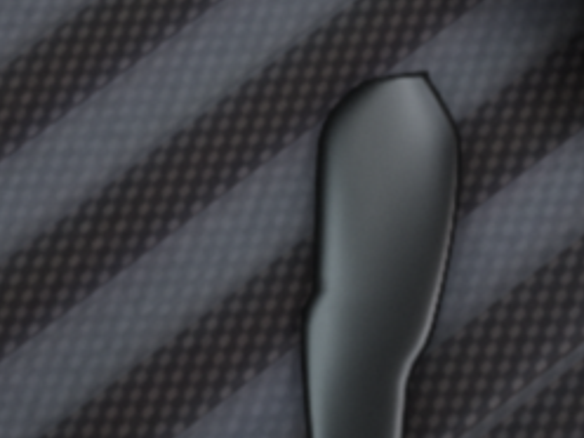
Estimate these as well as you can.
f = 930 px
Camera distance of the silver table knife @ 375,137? ~12.6 cm
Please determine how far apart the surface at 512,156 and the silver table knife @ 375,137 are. ~1.9 cm
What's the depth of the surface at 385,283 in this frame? ~12.1 cm
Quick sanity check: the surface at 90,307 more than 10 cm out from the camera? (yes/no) Yes
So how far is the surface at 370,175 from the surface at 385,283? ~1.5 cm
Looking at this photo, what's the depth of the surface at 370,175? ~12.5 cm
